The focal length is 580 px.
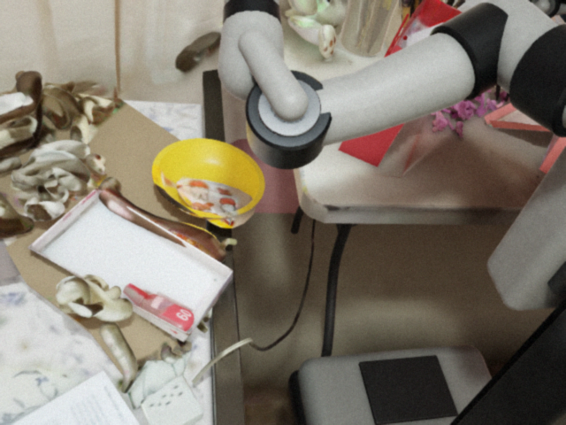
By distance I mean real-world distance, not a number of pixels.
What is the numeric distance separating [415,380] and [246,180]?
0.631 m

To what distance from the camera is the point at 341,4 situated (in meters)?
1.196

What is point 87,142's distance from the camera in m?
1.109

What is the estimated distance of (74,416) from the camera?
845mm

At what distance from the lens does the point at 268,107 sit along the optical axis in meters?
0.576

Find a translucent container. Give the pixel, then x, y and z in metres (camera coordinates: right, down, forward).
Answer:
(374, 14), at (0.183, -0.395, 1.162)

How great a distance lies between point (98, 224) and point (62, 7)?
0.498 meters

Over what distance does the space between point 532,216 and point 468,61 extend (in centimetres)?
25.7

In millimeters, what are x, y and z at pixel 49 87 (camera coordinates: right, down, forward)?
(-458, -245, 1140)

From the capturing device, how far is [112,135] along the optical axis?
46.07 inches

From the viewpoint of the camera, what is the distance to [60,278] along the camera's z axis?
94.8cm

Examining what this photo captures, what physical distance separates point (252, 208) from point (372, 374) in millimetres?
549

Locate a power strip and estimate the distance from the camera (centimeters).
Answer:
(168, 398), 87.3 centimeters

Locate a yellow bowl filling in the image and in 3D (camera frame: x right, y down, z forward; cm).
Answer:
[218,197], at (-11.5, -2.6, 103.9)

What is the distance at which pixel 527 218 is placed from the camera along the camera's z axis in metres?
0.761

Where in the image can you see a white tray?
[195,282]

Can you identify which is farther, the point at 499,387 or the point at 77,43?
the point at 77,43

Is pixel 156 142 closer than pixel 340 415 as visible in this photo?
Yes

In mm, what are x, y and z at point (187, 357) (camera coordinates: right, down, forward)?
(-152, 231, 931)

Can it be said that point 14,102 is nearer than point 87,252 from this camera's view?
No

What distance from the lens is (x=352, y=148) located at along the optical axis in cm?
100.6
